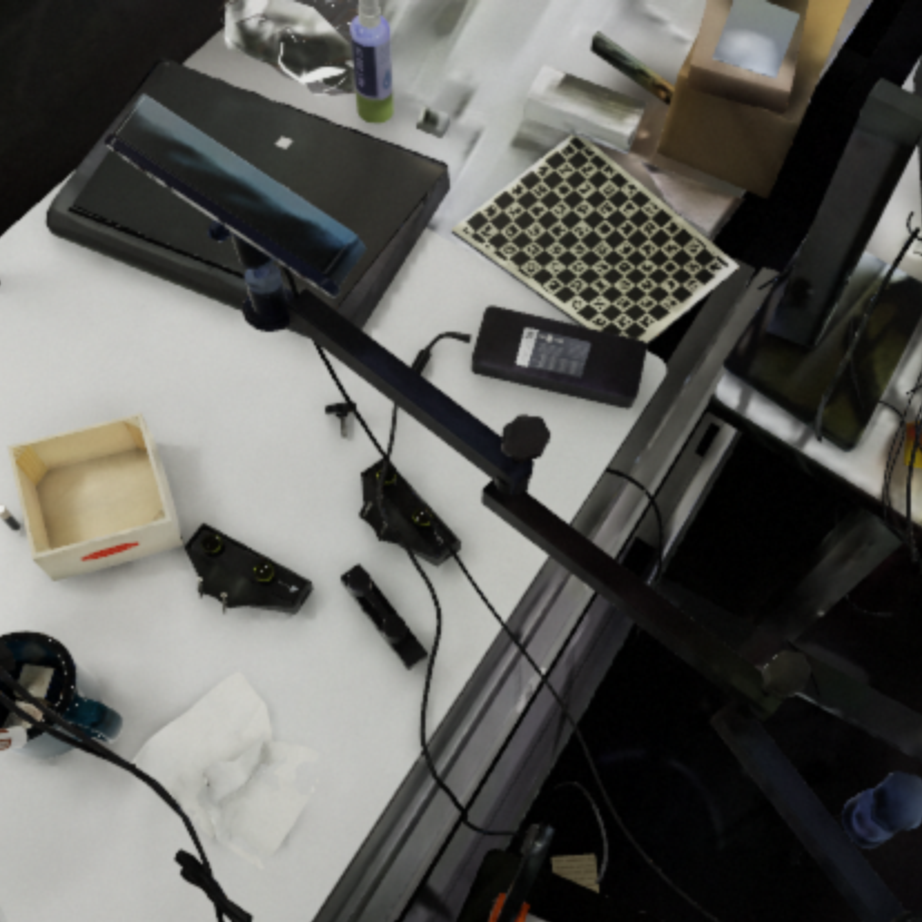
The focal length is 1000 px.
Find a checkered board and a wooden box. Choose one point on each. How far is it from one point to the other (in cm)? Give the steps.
Checkered board: at (593, 266), depth ≈ 126.7 cm
Wooden box: at (72, 506), depth ≈ 105.7 cm
Gap across the image ≈ 64.0 cm
Depth gap = 126.7 - 105.7 = 21.0 cm
Total distance = √(gap across the image² + depth gap²) = √(64.0² + 21.0²) = 67.4 cm
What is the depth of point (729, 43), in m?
1.23
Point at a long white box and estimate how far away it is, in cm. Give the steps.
Location: (555, 101)
Edges: (530, 89), (637, 129)
Apparent span = √((637 - 530)² + (129 - 89)²) = 114 px
Real span ≈ 15.4 cm
Depth = focal length × real span / apparent span = 1000 × 15.4 / 114 = 135.1 cm
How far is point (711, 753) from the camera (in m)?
1.83
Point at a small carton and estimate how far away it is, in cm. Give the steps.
Location: (756, 56)
Edges: (697, 37), (797, 57)
Apparent span = √((797 - 697)² + (57 - 37)²) = 102 px
Real span ≈ 12.7 cm
Depth = focal length × real span / apparent span = 1000 × 12.7 / 102 = 124.5 cm
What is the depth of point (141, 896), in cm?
91.8
